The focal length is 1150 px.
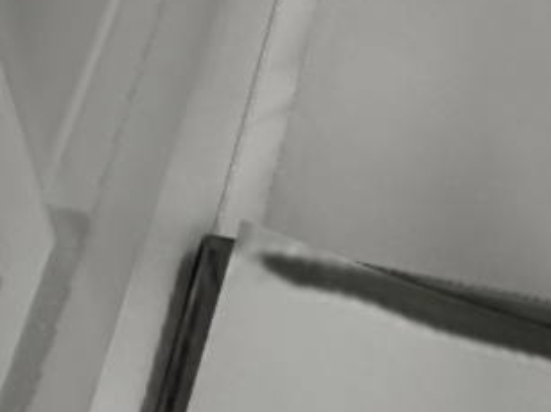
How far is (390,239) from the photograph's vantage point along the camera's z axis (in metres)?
0.46

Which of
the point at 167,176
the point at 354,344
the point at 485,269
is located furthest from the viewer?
the point at 485,269

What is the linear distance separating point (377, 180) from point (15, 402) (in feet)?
0.85

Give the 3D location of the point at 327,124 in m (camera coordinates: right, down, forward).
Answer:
(0.022, -0.035, 0.491)

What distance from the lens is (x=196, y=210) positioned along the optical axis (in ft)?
1.15

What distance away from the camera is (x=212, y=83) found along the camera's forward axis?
0.37 m

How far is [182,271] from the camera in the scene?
0.34 meters

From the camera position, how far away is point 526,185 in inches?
18.76

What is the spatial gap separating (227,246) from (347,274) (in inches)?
1.46

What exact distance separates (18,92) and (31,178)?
1.6cm

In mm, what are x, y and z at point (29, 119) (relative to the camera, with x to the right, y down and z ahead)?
(-45, -16, 217)

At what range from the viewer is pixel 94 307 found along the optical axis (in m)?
0.29

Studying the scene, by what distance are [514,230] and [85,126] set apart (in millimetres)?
254

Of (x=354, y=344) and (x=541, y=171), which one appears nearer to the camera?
(x=354, y=344)

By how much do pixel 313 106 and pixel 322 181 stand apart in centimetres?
3.8

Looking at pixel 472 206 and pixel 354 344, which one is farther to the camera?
pixel 472 206

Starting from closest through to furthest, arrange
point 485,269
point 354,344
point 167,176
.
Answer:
point 354,344 < point 167,176 < point 485,269

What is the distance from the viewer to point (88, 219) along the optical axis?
10.77 inches

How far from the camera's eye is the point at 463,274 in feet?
1.49

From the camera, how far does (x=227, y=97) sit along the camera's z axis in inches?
14.62

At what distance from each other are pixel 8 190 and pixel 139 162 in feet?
0.40

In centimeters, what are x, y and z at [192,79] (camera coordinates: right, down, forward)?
(-2.6, -4.0, 37.0)
